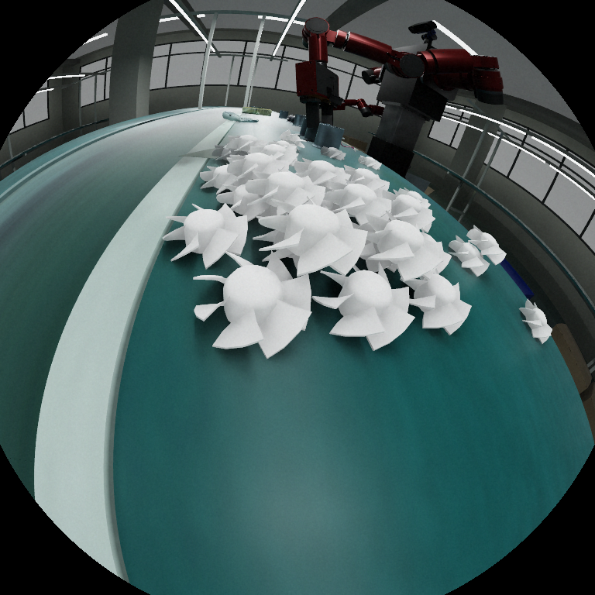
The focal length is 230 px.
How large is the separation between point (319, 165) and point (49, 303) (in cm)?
19.5

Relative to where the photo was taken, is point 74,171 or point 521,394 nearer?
point 521,394

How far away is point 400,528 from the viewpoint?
0.040 metres

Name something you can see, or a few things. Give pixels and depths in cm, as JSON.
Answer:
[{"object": "white fan wheel", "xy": [273, 301], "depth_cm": 7.6}]

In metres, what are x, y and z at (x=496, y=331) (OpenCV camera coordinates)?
(0.139, 0.024, 0.115)

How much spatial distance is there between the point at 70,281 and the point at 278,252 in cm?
11.9

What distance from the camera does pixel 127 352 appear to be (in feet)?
0.210

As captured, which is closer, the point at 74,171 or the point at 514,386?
the point at 514,386

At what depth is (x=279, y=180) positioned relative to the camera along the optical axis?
108mm

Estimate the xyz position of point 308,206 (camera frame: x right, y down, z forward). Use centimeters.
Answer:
(0.4, -3.6, 8.6)

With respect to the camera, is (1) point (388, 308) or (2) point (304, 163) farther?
(2) point (304, 163)

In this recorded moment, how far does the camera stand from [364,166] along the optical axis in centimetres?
35.7

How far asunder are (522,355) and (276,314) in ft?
0.581

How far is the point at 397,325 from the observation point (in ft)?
0.283

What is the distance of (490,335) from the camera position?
0.111 m

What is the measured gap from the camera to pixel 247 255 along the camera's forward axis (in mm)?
112

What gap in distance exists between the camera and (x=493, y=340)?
109mm
